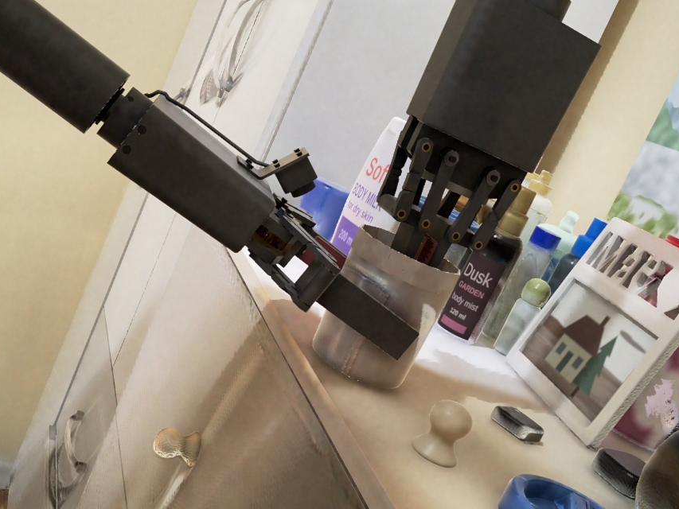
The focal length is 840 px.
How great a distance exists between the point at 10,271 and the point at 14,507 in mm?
472

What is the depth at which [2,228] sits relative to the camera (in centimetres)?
173.2

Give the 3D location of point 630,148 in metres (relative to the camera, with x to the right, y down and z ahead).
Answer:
(0.355, -0.129, 1.018)

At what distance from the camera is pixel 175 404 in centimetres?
80.6

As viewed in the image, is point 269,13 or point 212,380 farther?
point 269,13

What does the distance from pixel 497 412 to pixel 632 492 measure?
106mm

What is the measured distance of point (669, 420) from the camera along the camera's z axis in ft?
2.35

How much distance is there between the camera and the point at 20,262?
1.76 m

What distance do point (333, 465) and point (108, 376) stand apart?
2.890 ft

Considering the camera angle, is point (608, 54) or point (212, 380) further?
point (608, 54)

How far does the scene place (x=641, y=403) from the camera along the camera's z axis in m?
0.72

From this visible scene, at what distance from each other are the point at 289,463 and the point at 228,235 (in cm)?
15.3

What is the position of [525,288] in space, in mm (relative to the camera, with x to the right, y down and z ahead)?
(181, 33, 816)

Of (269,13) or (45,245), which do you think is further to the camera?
(45,245)

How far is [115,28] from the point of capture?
5.475 feet

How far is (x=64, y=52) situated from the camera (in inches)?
19.50

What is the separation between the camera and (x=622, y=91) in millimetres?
1068
